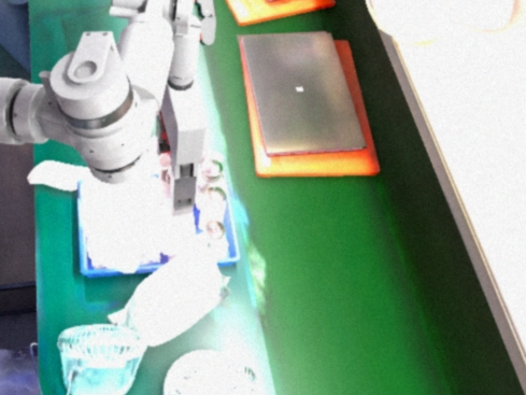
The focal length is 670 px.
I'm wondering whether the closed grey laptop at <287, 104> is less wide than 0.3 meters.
yes
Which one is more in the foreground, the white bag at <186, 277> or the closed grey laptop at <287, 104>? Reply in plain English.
The white bag is nearer the lens.
